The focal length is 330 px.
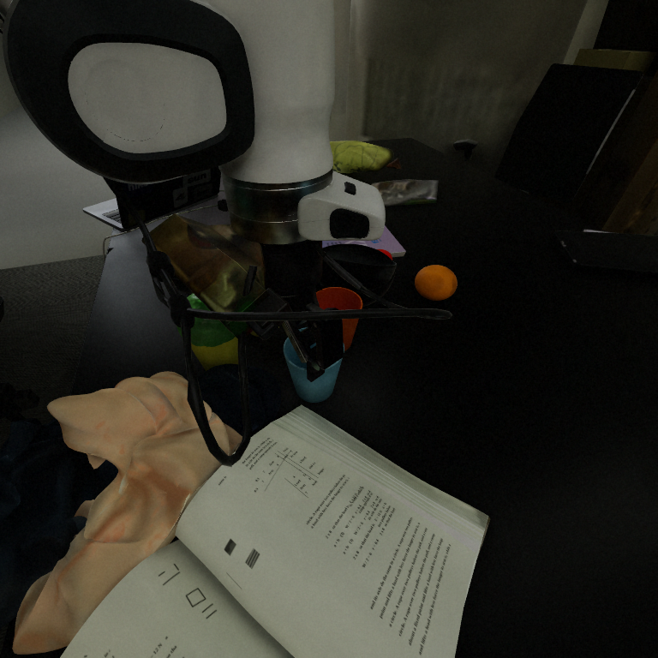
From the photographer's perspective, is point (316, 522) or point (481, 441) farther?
point (481, 441)

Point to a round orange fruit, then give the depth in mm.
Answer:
(431, 276), 594 mm

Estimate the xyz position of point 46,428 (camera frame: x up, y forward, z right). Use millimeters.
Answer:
(-109, 358, -309)

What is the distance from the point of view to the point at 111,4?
0.139m

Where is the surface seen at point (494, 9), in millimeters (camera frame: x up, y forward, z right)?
(1433, 1468, 744)

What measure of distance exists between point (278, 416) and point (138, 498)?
6.92 inches

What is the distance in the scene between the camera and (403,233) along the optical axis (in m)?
0.833

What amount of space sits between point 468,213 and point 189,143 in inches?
36.06

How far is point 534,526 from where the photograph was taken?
1.138 feet

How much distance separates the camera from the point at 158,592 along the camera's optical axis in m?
0.255

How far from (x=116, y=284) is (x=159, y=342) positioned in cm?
21.6

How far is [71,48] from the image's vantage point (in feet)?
0.453

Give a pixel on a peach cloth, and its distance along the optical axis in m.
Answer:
[116,536], 0.286 m

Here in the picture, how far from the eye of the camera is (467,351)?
0.533 metres

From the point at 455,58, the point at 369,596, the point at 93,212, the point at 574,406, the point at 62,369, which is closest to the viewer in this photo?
the point at 369,596

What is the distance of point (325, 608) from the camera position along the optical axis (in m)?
0.248

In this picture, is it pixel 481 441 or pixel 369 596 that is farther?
pixel 481 441

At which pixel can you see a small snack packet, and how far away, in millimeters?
(410, 188), 987 millimeters

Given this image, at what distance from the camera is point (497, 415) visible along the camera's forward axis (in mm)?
445

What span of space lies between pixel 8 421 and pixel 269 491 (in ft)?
4.868

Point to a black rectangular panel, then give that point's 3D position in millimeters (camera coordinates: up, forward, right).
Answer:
(561, 130), at (895, 1475, 1050)
